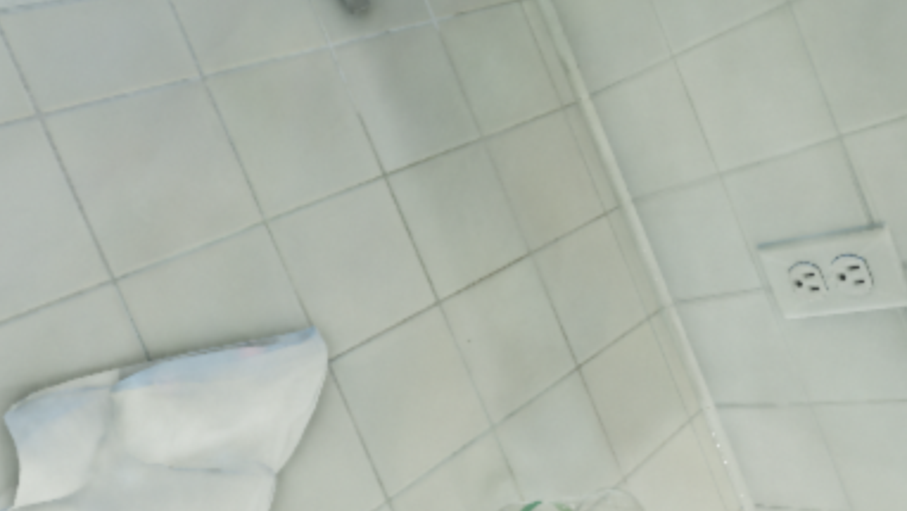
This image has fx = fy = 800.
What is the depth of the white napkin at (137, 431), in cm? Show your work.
Physical span: about 16.4 cm
Edges: (21, 401), (279, 469)
Span in pixels = sqrt((279 - 21)^2 + (469 - 401)^2) = 267 px
Distance from the camera = focal length * physical span / span in pixels = 800 * 16.4 / 267 = 49.1 cm
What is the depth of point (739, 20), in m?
0.649
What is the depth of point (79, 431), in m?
0.467
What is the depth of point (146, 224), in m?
0.524
